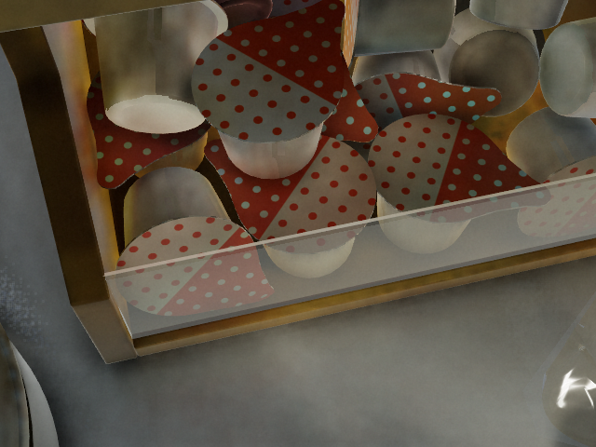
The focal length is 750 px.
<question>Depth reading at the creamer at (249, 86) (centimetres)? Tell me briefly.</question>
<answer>About 17.2 cm.</answer>
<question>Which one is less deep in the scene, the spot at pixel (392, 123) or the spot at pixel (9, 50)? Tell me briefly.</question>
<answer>the spot at pixel (9, 50)</answer>
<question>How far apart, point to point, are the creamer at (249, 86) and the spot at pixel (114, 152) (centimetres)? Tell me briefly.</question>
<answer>Roughly 4.3 cm.</answer>
